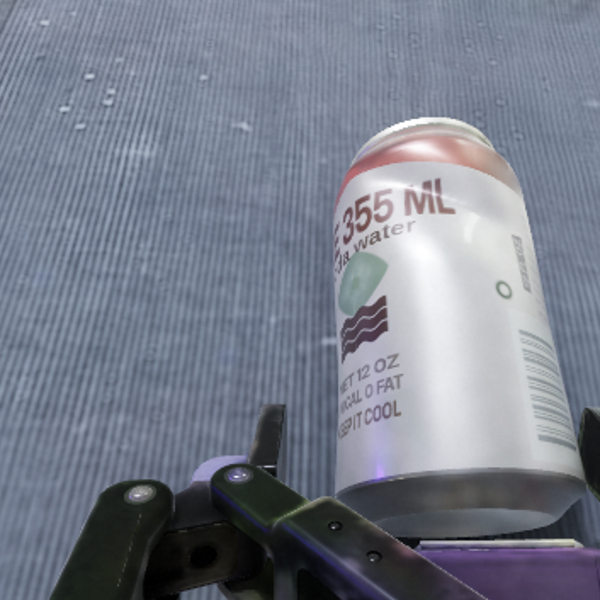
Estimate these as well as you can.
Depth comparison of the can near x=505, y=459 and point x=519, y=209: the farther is point x=519, y=209.
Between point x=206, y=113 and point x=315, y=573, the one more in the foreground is point x=315, y=573.
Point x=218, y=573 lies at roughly 10.7 cm from the camera.
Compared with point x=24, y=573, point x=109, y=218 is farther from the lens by 6.9 cm.
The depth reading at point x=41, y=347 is 20.1 cm.
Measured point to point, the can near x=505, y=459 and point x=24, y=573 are 14.3 cm apart.
